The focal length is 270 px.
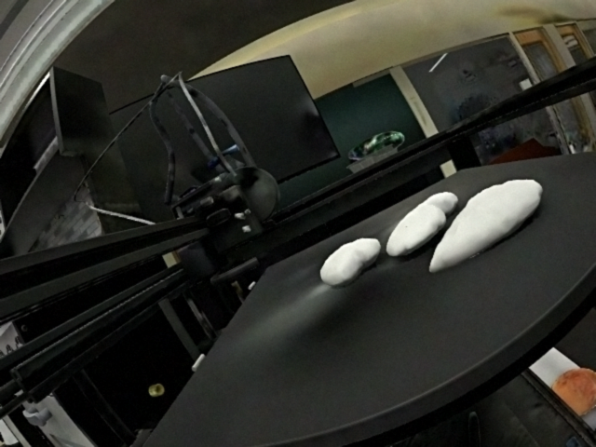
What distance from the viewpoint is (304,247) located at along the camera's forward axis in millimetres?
632

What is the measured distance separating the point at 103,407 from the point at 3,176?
64.5cm

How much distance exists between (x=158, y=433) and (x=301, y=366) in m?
0.054

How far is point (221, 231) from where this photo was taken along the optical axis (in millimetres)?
256

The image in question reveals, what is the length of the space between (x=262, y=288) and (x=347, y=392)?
5.93 inches

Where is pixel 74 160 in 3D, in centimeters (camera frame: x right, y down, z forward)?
(-37.7, -10.6, 33.4)

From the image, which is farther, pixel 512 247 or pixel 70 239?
pixel 70 239

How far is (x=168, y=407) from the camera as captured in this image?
0.148 metres

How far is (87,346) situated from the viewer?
0.116 meters

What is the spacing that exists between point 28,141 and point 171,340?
1.751 feet

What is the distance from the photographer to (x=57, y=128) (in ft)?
0.894

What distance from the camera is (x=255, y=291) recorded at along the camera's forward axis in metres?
0.197

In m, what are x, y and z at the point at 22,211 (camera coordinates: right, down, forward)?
(-0.541, -0.023, 0.327)

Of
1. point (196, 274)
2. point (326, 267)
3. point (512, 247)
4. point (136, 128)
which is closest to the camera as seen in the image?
point (512, 247)

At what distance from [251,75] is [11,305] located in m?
0.779

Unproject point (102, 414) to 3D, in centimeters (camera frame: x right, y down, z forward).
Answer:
(-11.5, 11.3, 9.9)

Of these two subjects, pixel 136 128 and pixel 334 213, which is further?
pixel 136 128

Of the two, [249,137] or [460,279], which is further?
[249,137]

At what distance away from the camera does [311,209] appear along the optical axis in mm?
344

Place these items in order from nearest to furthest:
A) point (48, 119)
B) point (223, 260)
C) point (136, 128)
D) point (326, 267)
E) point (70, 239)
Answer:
point (326, 267)
point (223, 260)
point (48, 119)
point (70, 239)
point (136, 128)

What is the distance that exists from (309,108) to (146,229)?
2.301 feet

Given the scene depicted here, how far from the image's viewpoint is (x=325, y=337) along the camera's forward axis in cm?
8.5

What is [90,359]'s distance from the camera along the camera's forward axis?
0.110 meters
